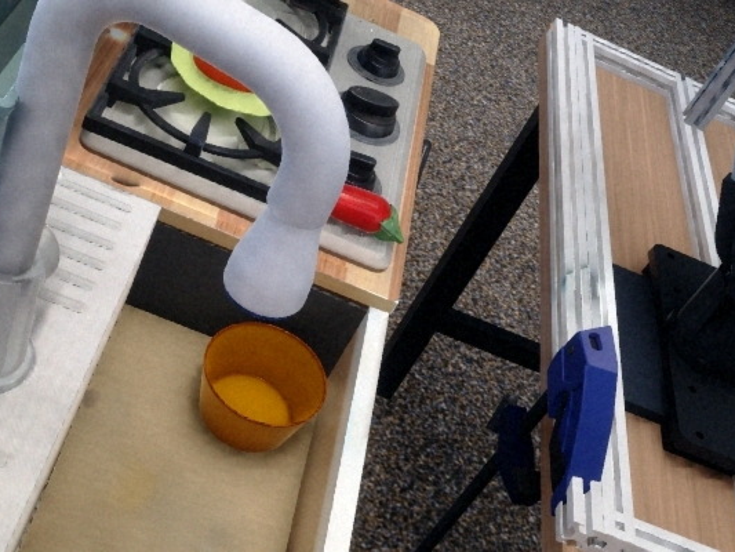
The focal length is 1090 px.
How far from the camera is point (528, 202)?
1.857 metres

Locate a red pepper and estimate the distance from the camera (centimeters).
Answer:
(349, 206), 69.9 centimeters

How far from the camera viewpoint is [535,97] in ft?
6.979

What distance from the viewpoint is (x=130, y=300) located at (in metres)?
0.729

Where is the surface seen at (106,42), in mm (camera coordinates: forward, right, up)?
(770, -184, 165)

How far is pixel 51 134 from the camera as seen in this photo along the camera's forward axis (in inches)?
17.36

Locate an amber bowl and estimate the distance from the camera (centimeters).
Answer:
[255,413], 70.8 centimeters

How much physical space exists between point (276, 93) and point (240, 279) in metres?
0.082

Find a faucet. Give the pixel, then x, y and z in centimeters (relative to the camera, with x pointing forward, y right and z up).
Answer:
[316, 167], at (40.1, -1.9, 4.0)

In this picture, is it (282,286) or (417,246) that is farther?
(417,246)

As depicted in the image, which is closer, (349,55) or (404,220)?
(404,220)

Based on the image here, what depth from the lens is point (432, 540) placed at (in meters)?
0.789

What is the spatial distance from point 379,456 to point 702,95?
582mm

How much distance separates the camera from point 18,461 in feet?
1.678

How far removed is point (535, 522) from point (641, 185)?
1.857 feet

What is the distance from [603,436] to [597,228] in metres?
0.240

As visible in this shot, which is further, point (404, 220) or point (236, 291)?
point (404, 220)

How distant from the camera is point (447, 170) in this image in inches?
71.81

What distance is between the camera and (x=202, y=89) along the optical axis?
2.325ft

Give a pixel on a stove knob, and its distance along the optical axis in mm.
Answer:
(363, 113), 793 mm

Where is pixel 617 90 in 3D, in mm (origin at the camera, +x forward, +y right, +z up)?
(1047, 238, 177)
